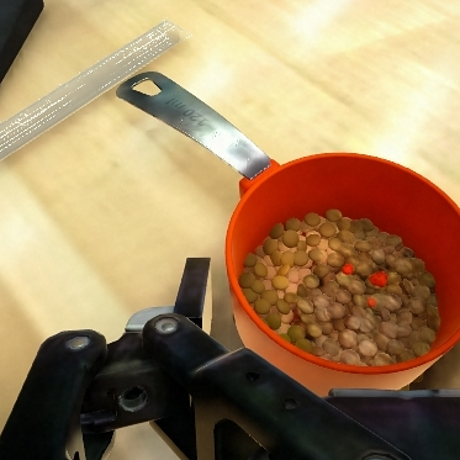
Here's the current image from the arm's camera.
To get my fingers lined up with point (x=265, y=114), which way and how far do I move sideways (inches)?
1 inch to the left
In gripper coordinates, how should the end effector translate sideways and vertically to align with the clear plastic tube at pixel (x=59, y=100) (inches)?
4 inches to the left and 2 inches up
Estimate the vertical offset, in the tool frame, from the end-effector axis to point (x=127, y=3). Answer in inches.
4 inches up
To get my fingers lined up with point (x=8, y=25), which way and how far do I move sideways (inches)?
6 inches to the left
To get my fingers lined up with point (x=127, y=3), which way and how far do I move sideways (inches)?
4 inches to the left
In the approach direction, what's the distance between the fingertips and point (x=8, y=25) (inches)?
approximately 4 inches
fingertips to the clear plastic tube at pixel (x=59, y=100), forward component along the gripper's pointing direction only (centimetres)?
approximately 6 centimetres
